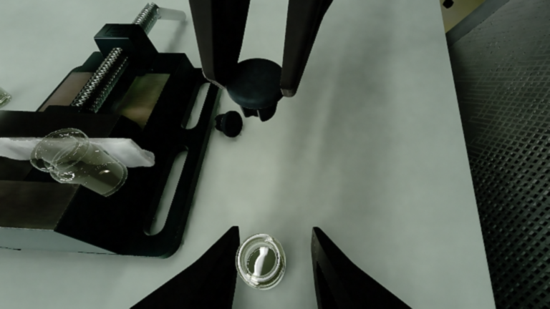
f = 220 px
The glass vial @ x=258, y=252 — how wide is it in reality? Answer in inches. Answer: About 0.8 inches.
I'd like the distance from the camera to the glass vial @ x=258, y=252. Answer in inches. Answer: About 4.6 inches.
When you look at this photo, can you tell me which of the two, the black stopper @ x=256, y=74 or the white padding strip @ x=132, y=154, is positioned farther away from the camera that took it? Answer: The white padding strip.
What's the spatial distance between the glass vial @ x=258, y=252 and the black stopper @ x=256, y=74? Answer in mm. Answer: About 91 millimetres.
